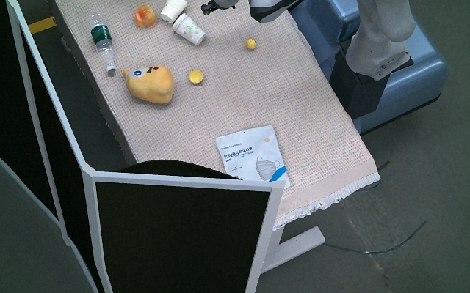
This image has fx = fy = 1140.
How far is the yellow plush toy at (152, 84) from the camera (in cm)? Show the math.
Actual span ~ 15.4 cm
Opposite edges: (126, 84), (173, 84)
Span in pixels = 173 - 126 = 47 px
Distance from the camera = focal length * actual span / span in pixels = 1140 * 15.4 / 47 = 373.5 cm
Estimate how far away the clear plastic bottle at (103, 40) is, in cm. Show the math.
Actual span ~ 5.9 cm
Opposite edges: (94, 44), (111, 38)
Span in pixels = sqrt((111 - 94)**2 + (44 - 38)**2) = 18 px
Distance from the camera = focal length * actual span / span in pixels = 1140 * 5.9 / 18 = 373.7 cm
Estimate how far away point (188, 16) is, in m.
3.886
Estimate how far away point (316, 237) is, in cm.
439.1
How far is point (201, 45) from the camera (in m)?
3.906
